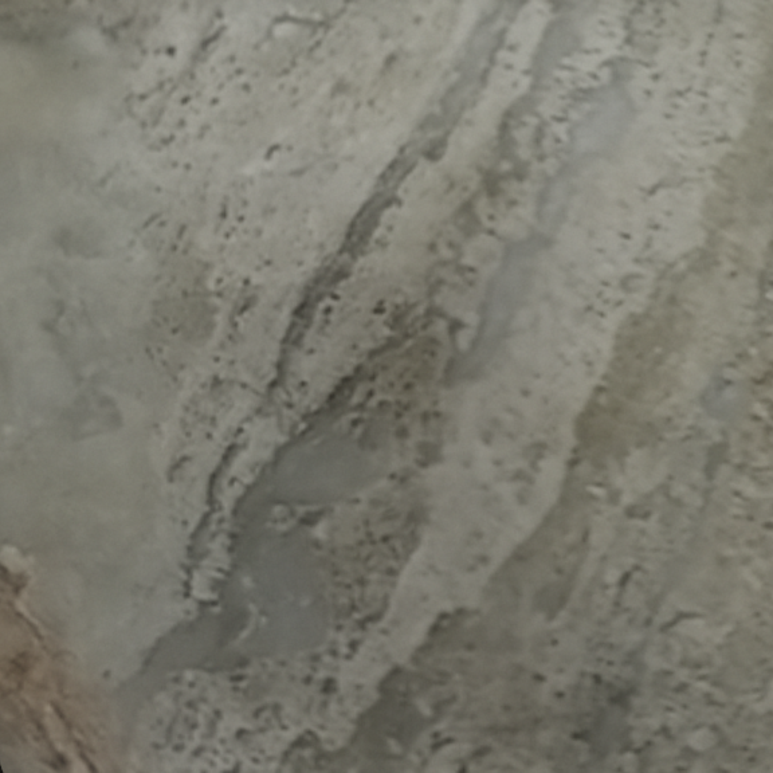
fingertips to the spot at (x=358, y=189), forward component along the gripper's pointing direction only? In centimeters, please. Round it.
about 13 cm

How far away along the pointing direction is the spot at (x=185, y=234) from the gripper fingertips? In centimeters, please. Round it.
about 13 cm

Could you tell me how far to the left or right the spot at (x=650, y=85) is from the fingers? In centimeters, please. Round it.
right 3 cm

Estimate how far the spot at (x=358, y=189) sits to the left or right of the gripper tips. In centimeters, please. Round it.
left 2 cm

